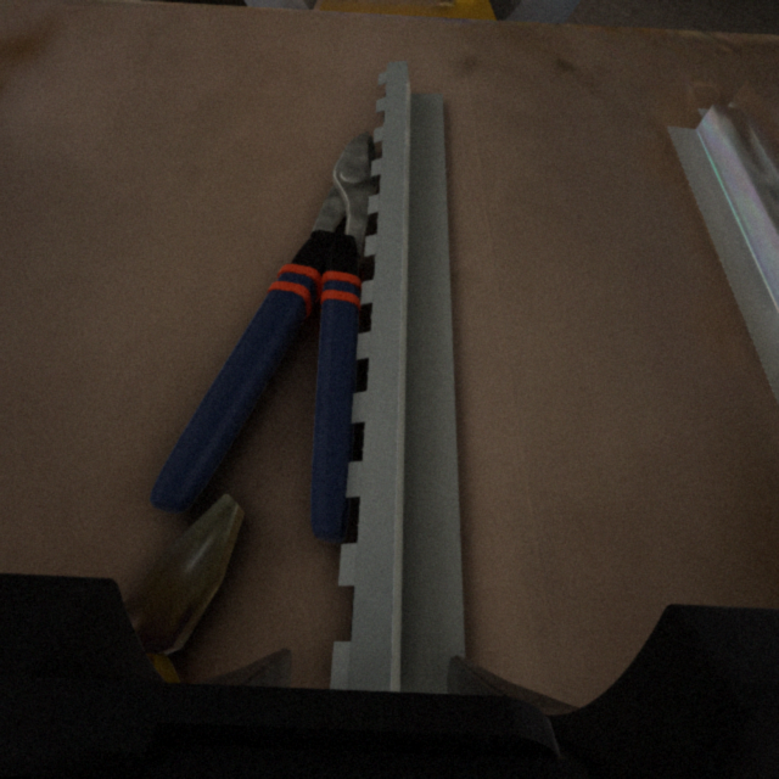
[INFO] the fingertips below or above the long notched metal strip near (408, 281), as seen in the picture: below
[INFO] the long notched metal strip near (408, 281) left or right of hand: right
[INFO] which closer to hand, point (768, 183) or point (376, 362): point (376, 362)
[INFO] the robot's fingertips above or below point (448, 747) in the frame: above
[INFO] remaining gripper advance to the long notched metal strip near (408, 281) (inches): 6.4
